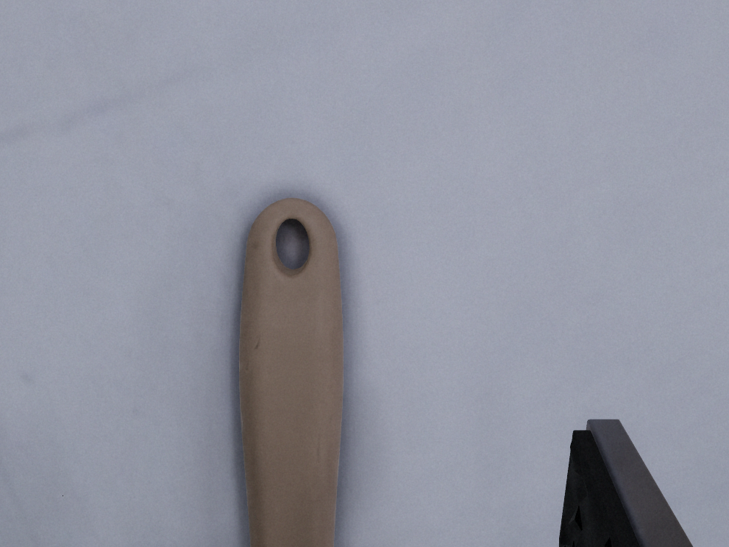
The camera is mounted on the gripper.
### Could you check if the spot at (363, 361) is closer to the camera than 12 cm? (yes/no)
No

### From the camera's point of view, is the spot at (18, 287) more than 30 cm away? (yes/no)
No

### Given 36 cm, is the spot at (318, 1) nearer the camera than that? (yes/no)
Yes

### Work out how far the spot at (542, 258) is from the camera's viewpoint. [centimetres]
That's 19.3 cm.

### If I drew a straight line from the spot at (318, 1) to the spot at (666, 244), how long would it be? [centimetres]
I'd say 9.0 cm.

### Kindly provide the distance between the spot at (363, 361) and the spot at (18, 287). [centimetres]
The distance is about 7.9 cm.

